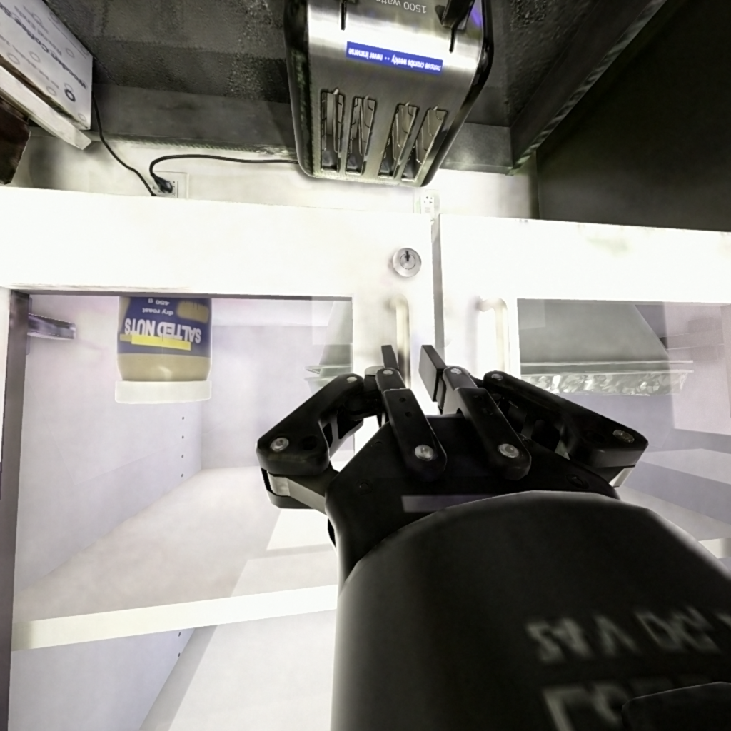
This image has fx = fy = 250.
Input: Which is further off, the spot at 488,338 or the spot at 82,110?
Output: spot at 82,110
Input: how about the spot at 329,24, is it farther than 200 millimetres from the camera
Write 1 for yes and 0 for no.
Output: 1
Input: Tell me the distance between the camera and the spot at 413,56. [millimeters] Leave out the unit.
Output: 326
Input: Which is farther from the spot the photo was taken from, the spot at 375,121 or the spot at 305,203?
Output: spot at 305,203
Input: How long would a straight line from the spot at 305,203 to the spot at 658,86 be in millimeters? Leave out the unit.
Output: 591
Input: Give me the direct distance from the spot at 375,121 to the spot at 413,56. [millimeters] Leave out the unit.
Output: 88
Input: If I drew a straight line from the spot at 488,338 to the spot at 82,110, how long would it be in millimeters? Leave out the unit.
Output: 762
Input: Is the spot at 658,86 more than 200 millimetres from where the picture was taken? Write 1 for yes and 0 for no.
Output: 1
